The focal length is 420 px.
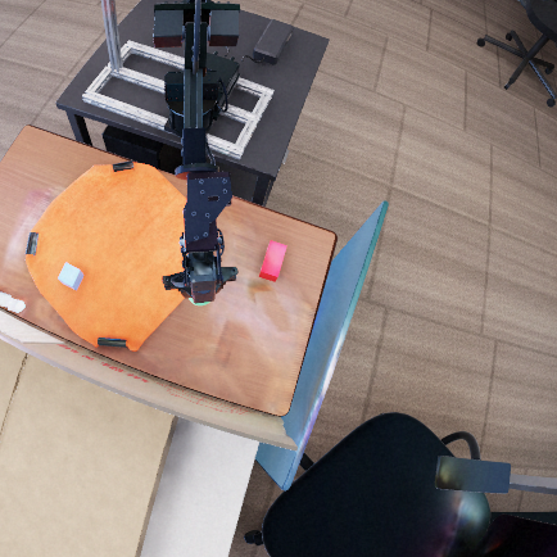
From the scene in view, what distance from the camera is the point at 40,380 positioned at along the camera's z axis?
56.0 cm

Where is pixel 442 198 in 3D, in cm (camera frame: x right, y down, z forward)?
(69.9, -33.7, 166.5)

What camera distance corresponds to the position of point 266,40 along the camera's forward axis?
0.882 metres

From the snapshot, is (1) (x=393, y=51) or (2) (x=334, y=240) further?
(1) (x=393, y=51)

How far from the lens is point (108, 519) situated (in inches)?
20.44

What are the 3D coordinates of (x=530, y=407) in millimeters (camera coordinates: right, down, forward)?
(1013, 561, 1445)

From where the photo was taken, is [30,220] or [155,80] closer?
[30,220]

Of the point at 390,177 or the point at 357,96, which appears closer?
the point at 390,177

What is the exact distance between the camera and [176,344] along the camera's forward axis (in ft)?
2.101

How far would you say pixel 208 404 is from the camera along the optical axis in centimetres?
57.6

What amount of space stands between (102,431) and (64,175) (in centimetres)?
44.8

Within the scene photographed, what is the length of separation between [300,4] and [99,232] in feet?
6.255

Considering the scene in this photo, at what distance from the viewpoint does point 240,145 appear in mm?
804

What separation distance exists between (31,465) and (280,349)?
17.43 inches

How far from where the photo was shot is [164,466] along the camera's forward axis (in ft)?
2.231

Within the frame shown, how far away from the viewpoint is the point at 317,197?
1560 millimetres

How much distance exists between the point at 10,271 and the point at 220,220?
384 millimetres

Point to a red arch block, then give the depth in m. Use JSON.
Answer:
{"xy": [271, 256], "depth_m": 0.680}
